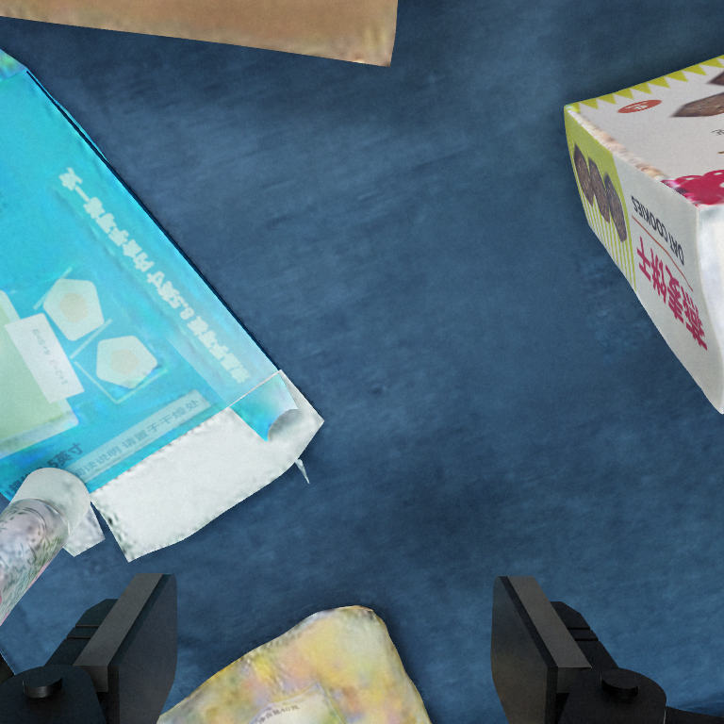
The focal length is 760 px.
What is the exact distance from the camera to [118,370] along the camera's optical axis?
1.126 feet

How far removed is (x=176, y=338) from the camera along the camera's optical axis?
33.4cm

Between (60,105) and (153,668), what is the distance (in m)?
0.237

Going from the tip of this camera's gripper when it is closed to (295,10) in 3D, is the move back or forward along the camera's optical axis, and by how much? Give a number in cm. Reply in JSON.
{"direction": "forward", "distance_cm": 6.1}

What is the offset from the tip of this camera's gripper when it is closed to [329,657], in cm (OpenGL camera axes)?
(-1.2, -10.2, -24.6)

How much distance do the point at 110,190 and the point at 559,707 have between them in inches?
10.41

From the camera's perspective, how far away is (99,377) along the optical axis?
0.345 m

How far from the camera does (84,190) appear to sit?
0.307m

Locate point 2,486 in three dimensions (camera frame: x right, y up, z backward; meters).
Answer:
(-0.178, -0.062, -0.377)

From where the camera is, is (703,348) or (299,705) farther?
(299,705)

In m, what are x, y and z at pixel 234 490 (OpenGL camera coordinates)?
(-0.060, -0.060, -0.357)

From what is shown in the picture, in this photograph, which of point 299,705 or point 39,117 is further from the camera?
point 299,705

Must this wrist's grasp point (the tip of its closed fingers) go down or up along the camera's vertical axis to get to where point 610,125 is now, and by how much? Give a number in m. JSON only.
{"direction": "up", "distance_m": 0.125}

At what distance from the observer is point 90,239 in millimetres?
316

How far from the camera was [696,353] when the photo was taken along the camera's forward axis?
0.599 feet

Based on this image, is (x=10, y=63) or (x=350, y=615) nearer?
(x=10, y=63)

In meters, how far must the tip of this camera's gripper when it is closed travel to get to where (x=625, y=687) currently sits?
0.061

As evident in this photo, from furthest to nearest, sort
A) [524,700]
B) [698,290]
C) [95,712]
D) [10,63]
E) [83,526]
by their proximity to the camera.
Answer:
1. [83,526]
2. [10,63]
3. [698,290]
4. [524,700]
5. [95,712]

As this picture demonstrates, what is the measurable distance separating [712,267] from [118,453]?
0.943ft

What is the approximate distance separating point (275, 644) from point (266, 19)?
0.309 meters

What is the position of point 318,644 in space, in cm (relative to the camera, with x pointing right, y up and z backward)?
(-2.3, -14.6, -39.4)

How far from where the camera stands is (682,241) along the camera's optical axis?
0.548 feet

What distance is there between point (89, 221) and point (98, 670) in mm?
239

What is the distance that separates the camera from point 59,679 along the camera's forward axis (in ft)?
0.332

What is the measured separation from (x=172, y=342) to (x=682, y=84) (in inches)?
8.83

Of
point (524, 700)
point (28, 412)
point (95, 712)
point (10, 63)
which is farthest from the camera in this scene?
point (28, 412)

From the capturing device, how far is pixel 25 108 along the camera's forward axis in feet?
0.966
